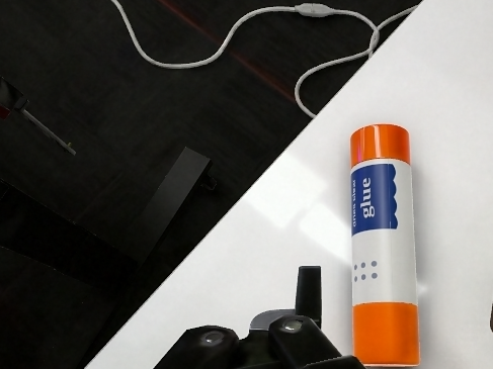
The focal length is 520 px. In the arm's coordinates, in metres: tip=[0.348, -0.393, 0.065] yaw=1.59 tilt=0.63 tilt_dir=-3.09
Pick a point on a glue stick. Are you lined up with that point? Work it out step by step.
Glue stick: pixel (381, 174)
Spot straight below the gripper: (391, 304)
Gap right in the picture ≈ -0.004 m
Gap up in the picture ≈ 0.056 m
Picture right, in the arm's axes = (cos(yaw), sin(yaw)) = (cos(1.59), sin(1.59)) = (-0.019, 1.000)
Picture up, in the arm's axes = (-sin(yaw), cos(yaw)) = (-1.000, -0.019)
Move = gap right * picture right + gap up * picture up = -0.004 * (-0.019, 1.000) + 0.056 * (-1.000, -0.019) = (-0.056, -0.005) m
New position = tip + move = (0.348, -0.393) + (-0.056, -0.005) = (0.292, -0.398) m
Distance to move = sqrt((-0.056)^2 + (-0.005)^2) = 0.056 m
Lined up (within 0.02 m)? 0.056 >= 0.02, so no
